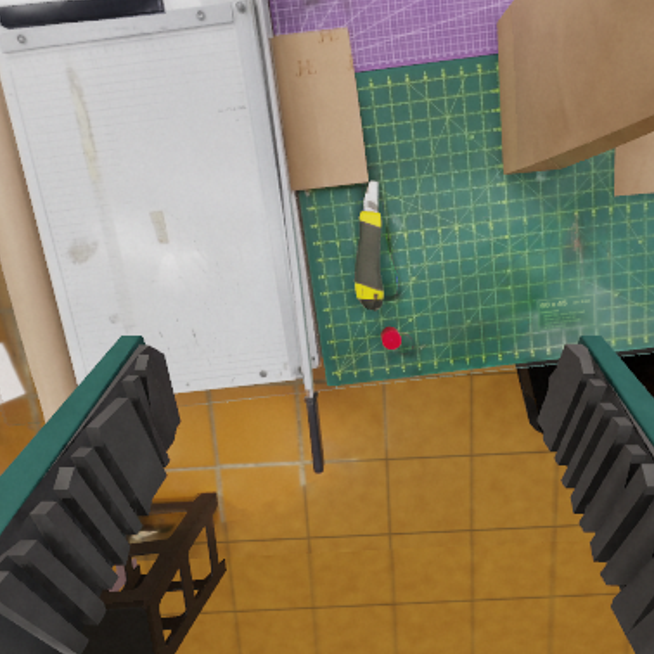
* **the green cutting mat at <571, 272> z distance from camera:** 58 cm
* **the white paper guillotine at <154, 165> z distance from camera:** 56 cm
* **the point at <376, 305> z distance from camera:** 59 cm
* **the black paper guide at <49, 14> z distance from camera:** 51 cm
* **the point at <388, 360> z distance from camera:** 63 cm
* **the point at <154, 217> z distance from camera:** 57 cm
